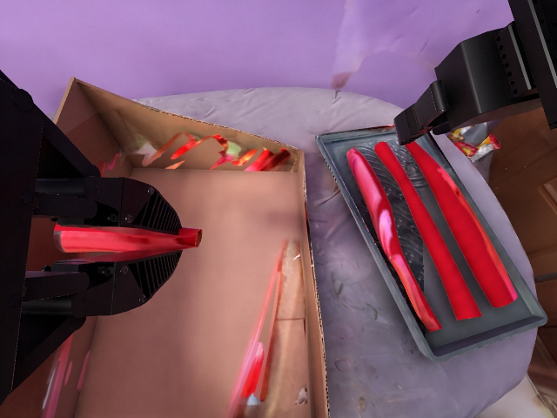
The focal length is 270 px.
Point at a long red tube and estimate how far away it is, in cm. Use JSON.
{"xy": [464, 298], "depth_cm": 30.8}
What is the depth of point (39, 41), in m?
0.353
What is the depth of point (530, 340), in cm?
33.2
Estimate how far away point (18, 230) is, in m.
0.064
